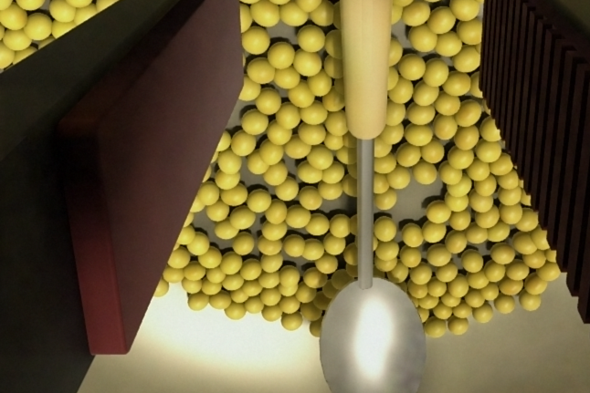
### Which vertical way does the arm shift, in its camera's picture, to aim straight at the wooden-handled utensil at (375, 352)? Reply in plain English.
As shown by the wrist cam, the gripper reaches the wooden-handled utensil in aim by moving down.

### Euclidean distance, fingertips → the surface at (384, 148)? Reply in plain English.
The surface at (384, 148) sits 8.5 cm from the gripper's fingertips.

### How far in front of the end effector tip, along its axis, is the wooden-handled utensil? Reply in plain English.
In the gripper's forward direction, the gap from the tips to the wooden-handled utensil measures 7.6 cm.

### Left/right offset of the wooden-handled utensil with respect to the end effector? Reply in plain English.
The lateral offset of the wooden-handled utensil from the gripper fingertips is 0.6 cm right.

